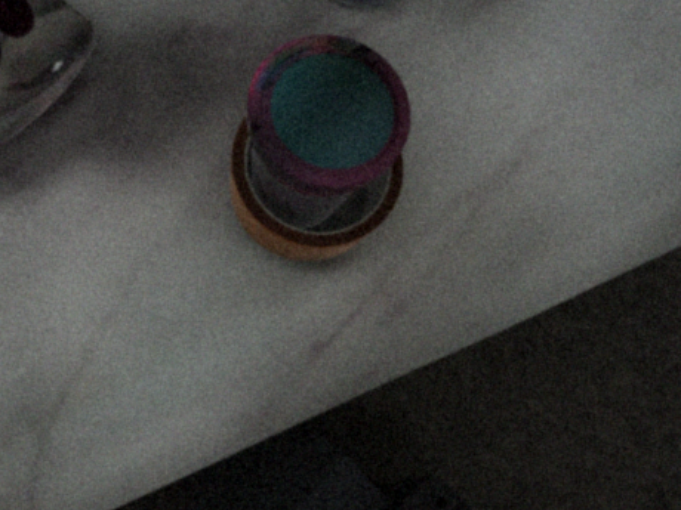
The camera is separated from the orange tape roll located at (259, 228) by 251 mm.
The direct distance between the orange tape roll located at (259, 228) and the point at (94, 215) works out to 104 mm.
The picture puts the point at (437, 419) at a depth of 1038 mm.
The range from the camera to the point at (94, 215) is 260 mm.
The point at (224, 271) is at a depth of 274 mm.
